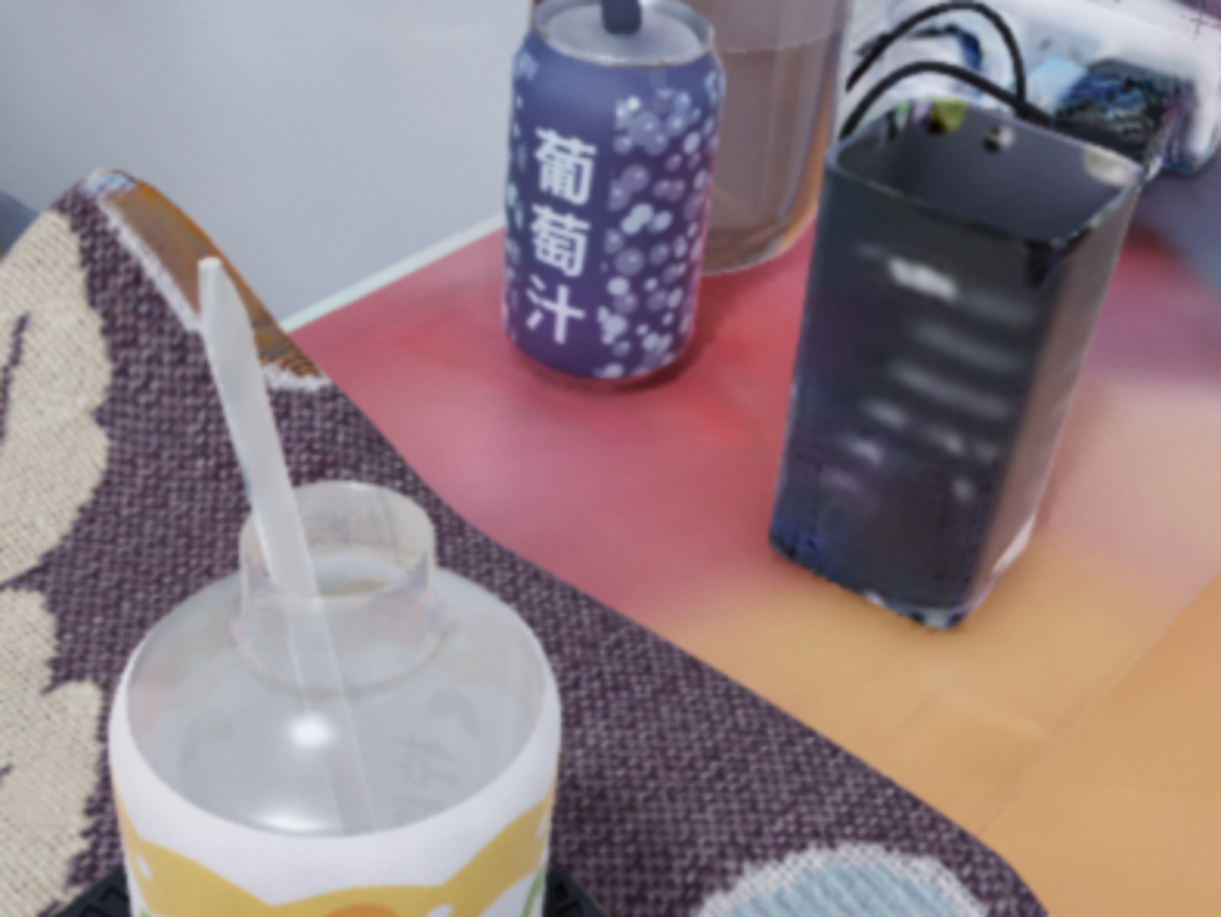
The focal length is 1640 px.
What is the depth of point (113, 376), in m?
0.456
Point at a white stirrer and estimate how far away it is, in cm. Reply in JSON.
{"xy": [227, 354], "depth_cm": 19.9}
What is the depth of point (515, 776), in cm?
22.5
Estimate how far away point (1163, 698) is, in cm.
44.5
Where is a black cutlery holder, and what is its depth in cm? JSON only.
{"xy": [949, 407], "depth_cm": 41.6}
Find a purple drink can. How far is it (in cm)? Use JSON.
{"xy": [618, 252], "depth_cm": 49.5}
